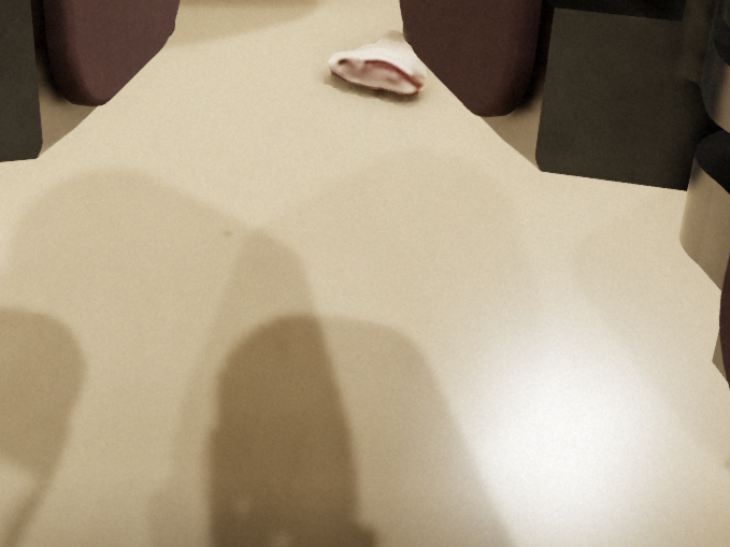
The straight-line distance between the fabric offcut located at column 362, row 66 and pixel column 54, row 104 is 93mm.
Taking depth into account, pixel column 10, row 32 and pixel column 412, row 0 are 45mm apart.
From where the picture was taken, the fabric offcut located at column 362, row 66 is about 201mm away.
For pixel column 54, row 104 versus pixel column 426, row 80, the deeper object is pixel column 426, row 80.
Pixel column 682, row 10 has a depth from the camera of 106mm.
The nearer to the camera, of pixel column 412, row 0 and pixel column 10, row 32, is pixel column 10, row 32.
The distance from the camera to pixel column 41, row 140 is 112mm.
From the viewpoint of this photo, pixel column 106, row 5 is 116mm away.
